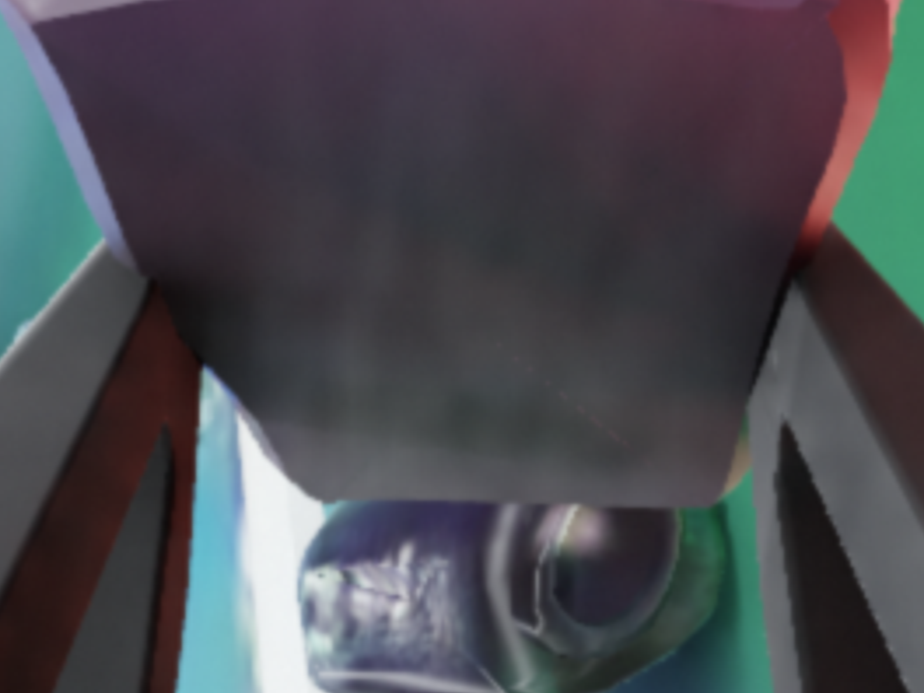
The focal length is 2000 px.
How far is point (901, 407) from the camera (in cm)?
10.0
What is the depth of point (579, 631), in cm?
42.0
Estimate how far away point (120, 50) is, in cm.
9.0
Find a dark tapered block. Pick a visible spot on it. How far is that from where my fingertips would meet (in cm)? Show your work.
Where the fingertips would meet: pixel (474, 264), depth ≈ 13.3 cm
Dark tapered block: pixel (425, 110), depth ≈ 9.5 cm
Ahead = object depth - fingertip depth = 9.5 - 13.3 = -3.8 cm
Right of the fingertips ≈ -0.3 cm
Down from the fingertips ≈ -1.0 cm
Distance = √(ahead² + right² + down²) = √((-3.8)² + (-0.3)² + (-1.0)²) = 3.9 cm
